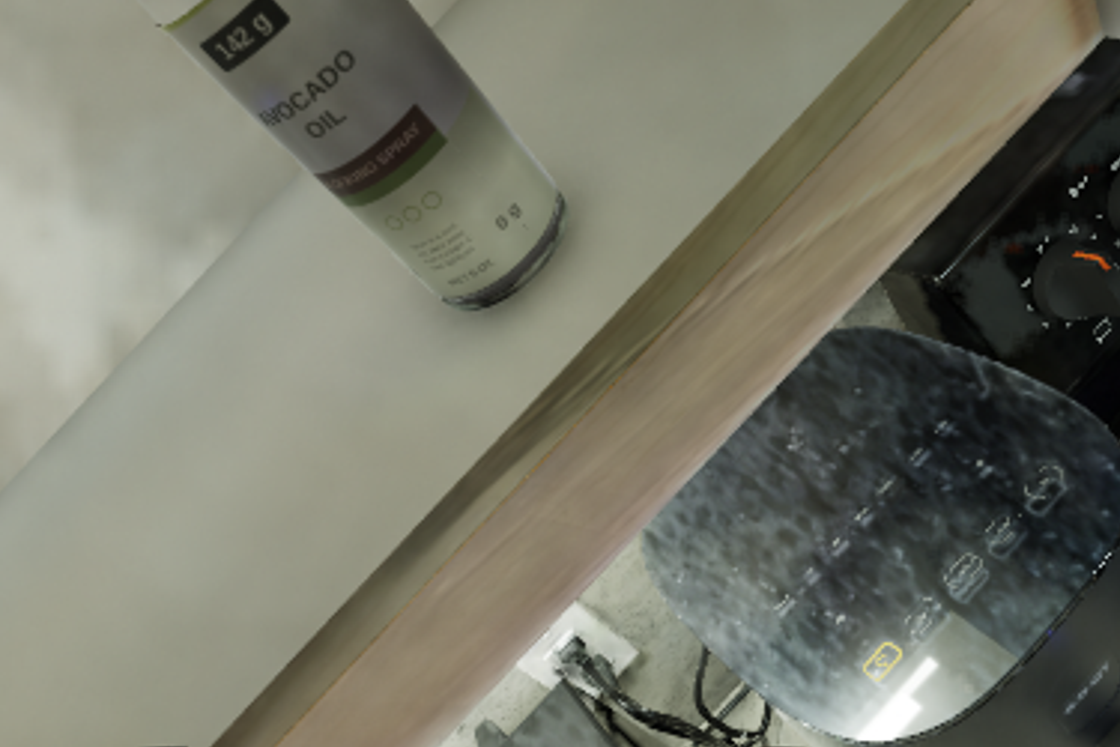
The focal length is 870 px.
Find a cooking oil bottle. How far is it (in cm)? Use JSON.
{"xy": [341, 91], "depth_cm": 22.2}
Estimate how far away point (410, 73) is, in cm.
22.9
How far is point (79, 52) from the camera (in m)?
0.404
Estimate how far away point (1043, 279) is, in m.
0.556
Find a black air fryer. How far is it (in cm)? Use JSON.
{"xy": [957, 482], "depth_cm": 51.6}
